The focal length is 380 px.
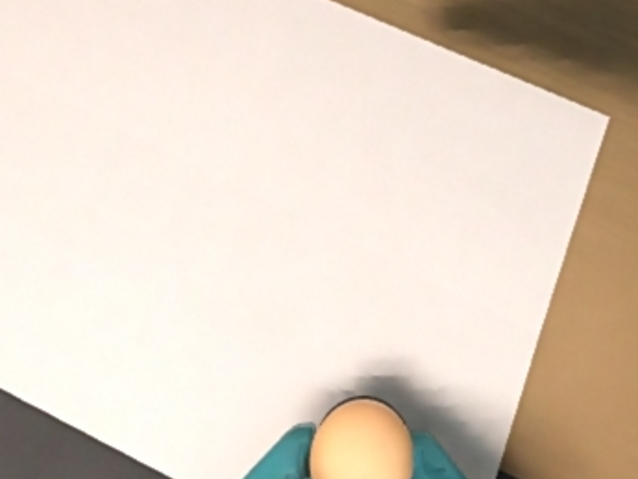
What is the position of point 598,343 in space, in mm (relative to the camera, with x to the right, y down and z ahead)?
(113, 42, 131)

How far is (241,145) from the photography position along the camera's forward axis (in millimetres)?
178

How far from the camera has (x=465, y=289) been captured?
0.474 feet

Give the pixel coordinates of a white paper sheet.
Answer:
[404,198]

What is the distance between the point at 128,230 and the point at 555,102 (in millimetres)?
194

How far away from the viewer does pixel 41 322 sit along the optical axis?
0.162 metres

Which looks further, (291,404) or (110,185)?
(110,185)

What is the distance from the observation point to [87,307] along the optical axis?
0.161m

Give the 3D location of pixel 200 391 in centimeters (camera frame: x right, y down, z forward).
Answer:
(-3.9, 5.6, 14.5)

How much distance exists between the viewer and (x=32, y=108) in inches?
7.71

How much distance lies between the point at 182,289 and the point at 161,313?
0.011 meters

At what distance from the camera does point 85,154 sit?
0.185 m

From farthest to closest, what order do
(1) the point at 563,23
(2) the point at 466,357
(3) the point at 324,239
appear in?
(1) the point at 563,23 > (3) the point at 324,239 > (2) the point at 466,357

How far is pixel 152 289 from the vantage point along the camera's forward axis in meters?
0.160

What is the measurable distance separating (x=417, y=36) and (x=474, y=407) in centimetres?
17.1

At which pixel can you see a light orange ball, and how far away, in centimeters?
(357, 459), 7.9 centimeters

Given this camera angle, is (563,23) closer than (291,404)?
No

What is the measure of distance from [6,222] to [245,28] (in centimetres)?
13.0

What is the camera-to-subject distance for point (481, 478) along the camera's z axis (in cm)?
12.1
